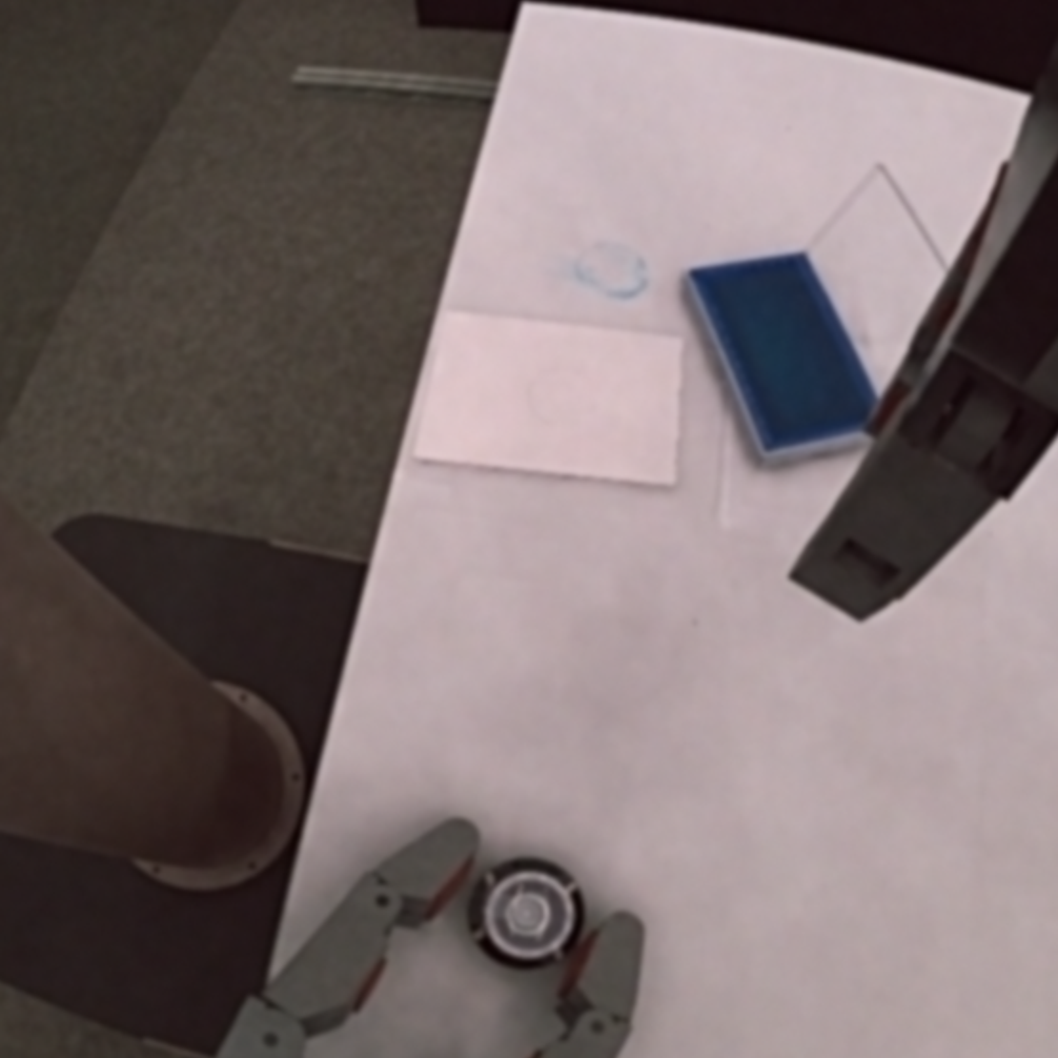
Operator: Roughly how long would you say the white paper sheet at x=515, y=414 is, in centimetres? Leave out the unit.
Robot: 14.6
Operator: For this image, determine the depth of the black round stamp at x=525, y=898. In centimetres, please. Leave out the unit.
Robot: 32.2
